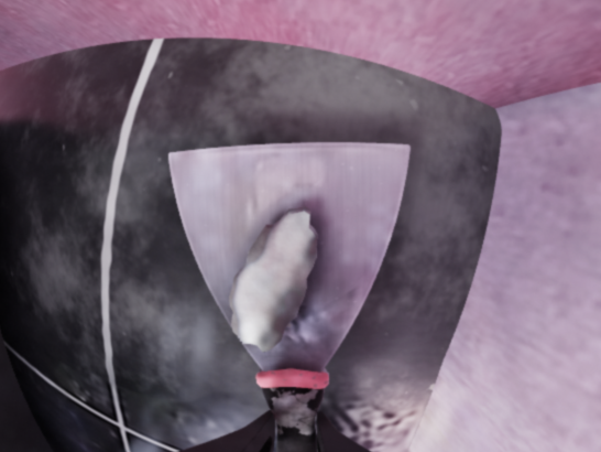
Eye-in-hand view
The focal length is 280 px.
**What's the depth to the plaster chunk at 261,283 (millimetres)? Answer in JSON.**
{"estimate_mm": 92}

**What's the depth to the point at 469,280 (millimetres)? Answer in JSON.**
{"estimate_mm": 139}

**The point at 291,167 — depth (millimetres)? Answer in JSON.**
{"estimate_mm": 98}

